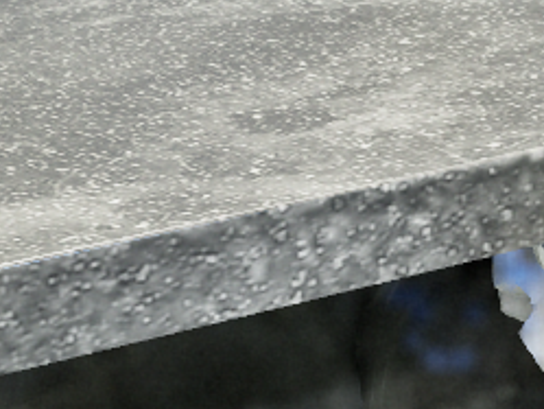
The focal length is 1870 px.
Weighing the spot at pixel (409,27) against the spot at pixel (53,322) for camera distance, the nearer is the spot at pixel (53,322).
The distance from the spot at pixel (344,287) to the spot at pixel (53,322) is 9.6 centimetres.
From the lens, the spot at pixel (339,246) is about 58.1 centimetres away.
